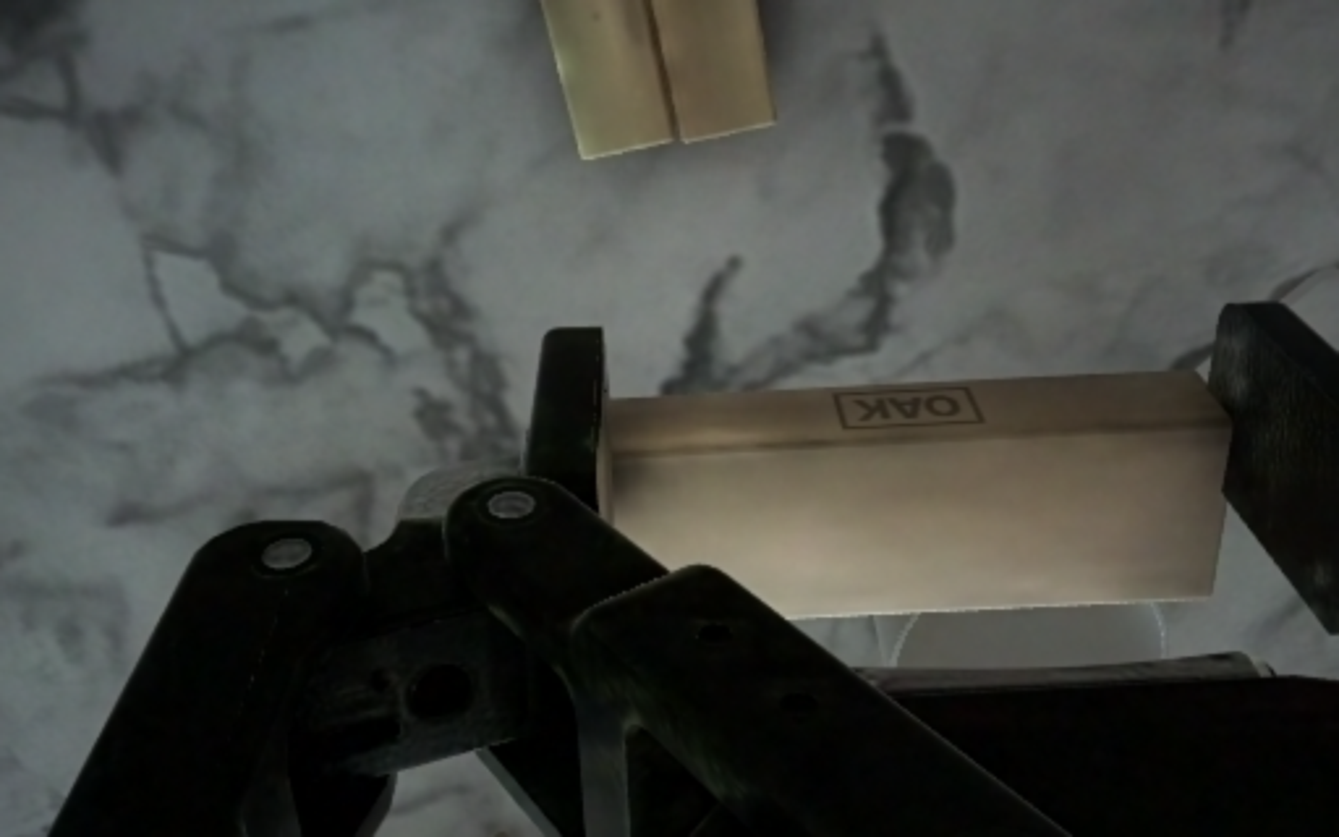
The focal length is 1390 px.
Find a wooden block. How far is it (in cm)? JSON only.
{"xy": [819, 540], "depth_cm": 16.6}
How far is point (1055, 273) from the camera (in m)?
0.247
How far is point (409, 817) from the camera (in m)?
0.307
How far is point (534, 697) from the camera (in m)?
0.123
